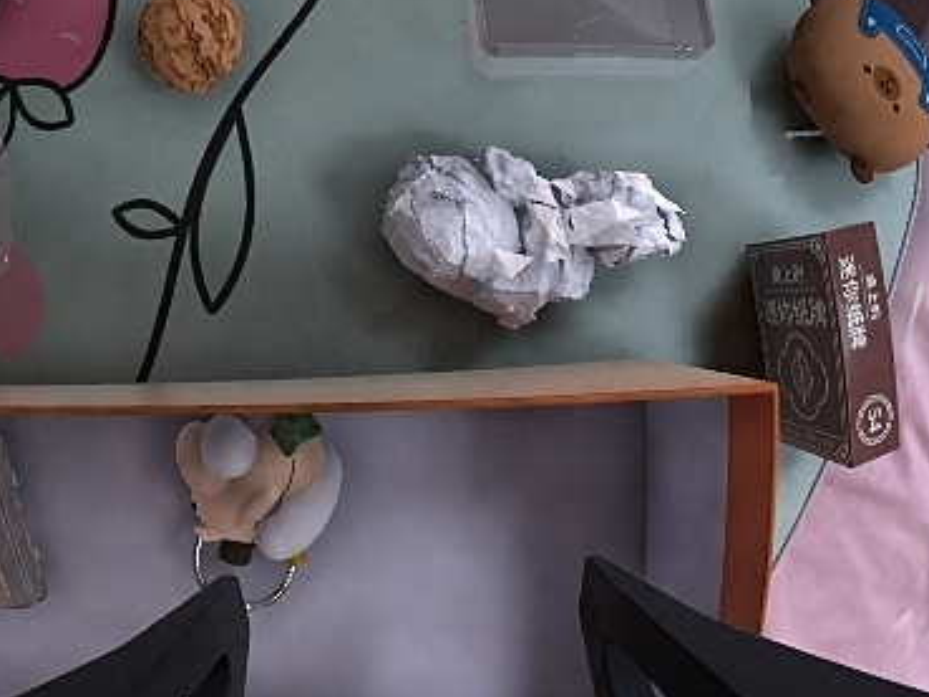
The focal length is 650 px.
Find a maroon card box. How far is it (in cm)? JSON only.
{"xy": [816, 320], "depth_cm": 14.4}
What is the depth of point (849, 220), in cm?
17.6
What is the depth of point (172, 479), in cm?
17.6
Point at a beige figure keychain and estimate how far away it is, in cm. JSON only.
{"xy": [280, 494], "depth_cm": 14.6}
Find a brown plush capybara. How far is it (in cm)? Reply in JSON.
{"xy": [847, 76], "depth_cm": 14.7}
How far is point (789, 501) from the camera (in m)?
0.176
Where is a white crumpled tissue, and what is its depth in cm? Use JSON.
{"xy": [482, 225], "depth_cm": 14.9}
